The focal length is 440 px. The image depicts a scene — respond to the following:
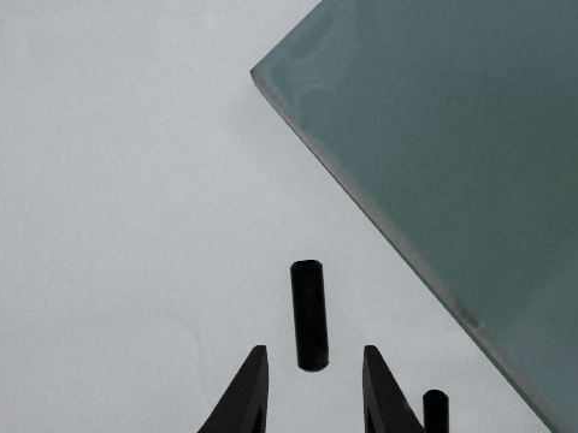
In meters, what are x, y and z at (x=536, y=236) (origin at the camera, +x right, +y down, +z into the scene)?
(0.086, 0.007, 0.146)

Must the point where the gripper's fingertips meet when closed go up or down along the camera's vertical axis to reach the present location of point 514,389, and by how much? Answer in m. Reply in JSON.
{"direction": "down", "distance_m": 0.028}

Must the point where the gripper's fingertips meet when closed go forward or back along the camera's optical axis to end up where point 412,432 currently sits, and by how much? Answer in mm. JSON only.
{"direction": "back", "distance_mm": 40}

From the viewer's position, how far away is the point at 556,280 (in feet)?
0.48

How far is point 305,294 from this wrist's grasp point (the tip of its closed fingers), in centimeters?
4.6

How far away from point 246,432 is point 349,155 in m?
0.10

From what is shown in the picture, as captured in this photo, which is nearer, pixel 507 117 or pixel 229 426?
pixel 229 426

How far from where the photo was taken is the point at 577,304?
0.475ft

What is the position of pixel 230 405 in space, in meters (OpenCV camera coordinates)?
(-0.012, 0.041, 0.095)

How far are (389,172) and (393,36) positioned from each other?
0.05 meters

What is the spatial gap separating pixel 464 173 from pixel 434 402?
0.292ft

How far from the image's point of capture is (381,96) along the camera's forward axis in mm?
153

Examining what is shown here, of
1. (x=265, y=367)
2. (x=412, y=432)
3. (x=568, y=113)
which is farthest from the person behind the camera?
(x=568, y=113)

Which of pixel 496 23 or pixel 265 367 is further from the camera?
pixel 496 23

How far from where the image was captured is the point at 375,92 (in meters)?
0.15

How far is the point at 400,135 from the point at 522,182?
45 millimetres

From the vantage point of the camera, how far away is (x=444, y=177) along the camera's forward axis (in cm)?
15.1

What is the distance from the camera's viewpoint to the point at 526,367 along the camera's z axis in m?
0.15

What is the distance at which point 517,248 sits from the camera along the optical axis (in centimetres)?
14.7

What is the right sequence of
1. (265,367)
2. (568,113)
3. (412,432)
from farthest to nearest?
(568,113)
(265,367)
(412,432)

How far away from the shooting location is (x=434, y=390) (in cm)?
17.4

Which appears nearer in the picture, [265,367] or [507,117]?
[265,367]

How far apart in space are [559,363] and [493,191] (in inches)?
2.56

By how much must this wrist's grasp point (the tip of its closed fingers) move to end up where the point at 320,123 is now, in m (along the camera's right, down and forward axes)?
(0.004, -0.074, 0.034)

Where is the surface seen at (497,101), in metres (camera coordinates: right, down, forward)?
(0.072, -0.039, 0.145)

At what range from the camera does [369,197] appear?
0.514 ft
